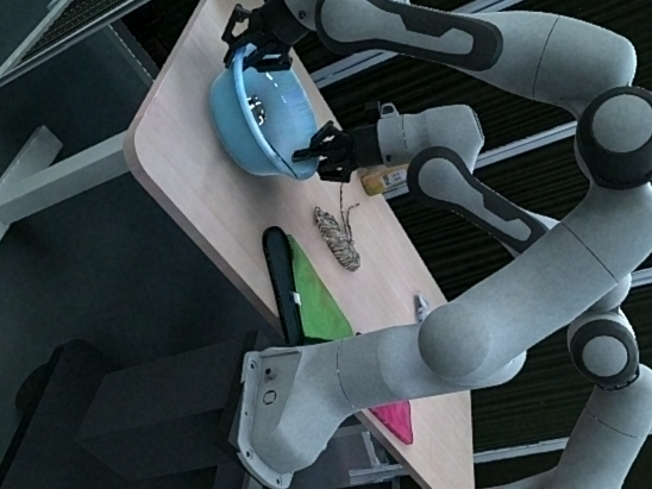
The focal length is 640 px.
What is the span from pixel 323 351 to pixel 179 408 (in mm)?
249

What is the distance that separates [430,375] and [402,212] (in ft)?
4.86

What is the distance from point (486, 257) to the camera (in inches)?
90.03

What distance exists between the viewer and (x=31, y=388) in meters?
1.41

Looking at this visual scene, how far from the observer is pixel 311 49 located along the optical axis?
1919 millimetres

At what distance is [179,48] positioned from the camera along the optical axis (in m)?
1.11

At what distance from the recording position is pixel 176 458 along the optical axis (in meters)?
1.07

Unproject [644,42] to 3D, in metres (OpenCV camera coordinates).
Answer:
(0.906, -0.574, 1.828)

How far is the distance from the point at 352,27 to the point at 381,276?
0.85m

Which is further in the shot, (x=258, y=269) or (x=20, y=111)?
(x=20, y=111)

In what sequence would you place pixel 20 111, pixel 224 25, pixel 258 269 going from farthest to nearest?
pixel 20 111
pixel 224 25
pixel 258 269

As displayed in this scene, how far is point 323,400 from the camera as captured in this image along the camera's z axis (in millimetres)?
917

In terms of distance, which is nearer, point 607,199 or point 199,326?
point 607,199

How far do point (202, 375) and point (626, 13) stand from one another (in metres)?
1.51

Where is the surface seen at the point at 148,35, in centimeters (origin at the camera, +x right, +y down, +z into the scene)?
(-52.3, -61.5, 195.3)

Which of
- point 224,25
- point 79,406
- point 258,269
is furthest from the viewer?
point 79,406

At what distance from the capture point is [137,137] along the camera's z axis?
0.93 metres

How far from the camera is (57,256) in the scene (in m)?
1.64

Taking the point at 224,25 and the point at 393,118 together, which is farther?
the point at 224,25

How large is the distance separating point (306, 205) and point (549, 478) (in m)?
0.72

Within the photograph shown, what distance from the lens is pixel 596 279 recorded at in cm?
78.9

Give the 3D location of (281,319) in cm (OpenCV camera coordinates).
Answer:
(-7.8, 13.1, 111.9)

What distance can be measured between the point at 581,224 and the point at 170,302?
4.670ft
